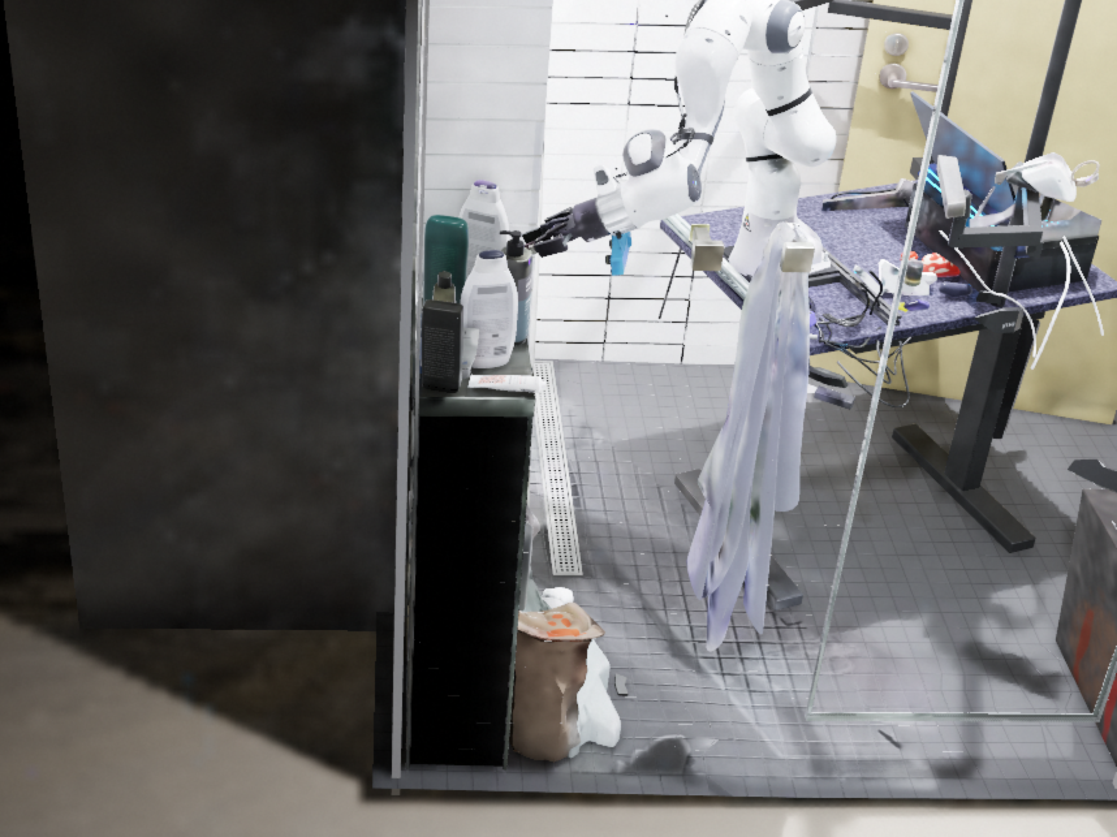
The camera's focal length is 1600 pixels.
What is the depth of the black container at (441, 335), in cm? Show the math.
Actual span ~ 16.8 cm
Endpoints: (441, 300), (441, 391)
Span in the image = 391 - 300 = 91 px
Depth = focal length * actual span / span in the image = 1600 * 16.8 / 91 = 295.4 cm
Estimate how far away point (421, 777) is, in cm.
326.9
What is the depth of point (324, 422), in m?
3.386
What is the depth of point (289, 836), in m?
3.205
